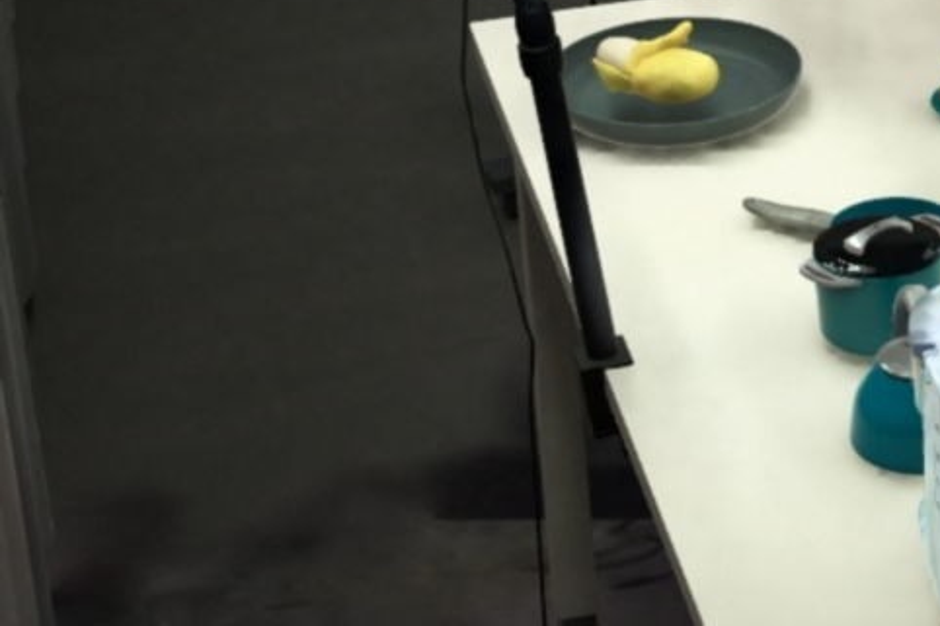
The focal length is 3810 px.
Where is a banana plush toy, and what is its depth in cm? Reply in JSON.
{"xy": [652, 65], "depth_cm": 358.8}
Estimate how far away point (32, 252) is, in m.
4.963
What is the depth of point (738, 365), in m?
3.204
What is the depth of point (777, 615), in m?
2.852
